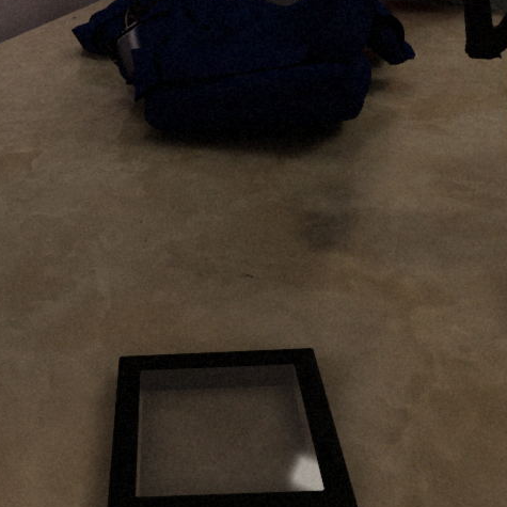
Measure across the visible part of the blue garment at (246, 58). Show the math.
Real size ≈ 20.8 cm
Opposite edges: (109, 58), (414, 58)
Size in the image = 414 − 109 = 305 px
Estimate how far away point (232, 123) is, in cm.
41.6
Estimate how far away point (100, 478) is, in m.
0.21
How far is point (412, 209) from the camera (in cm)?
33.8
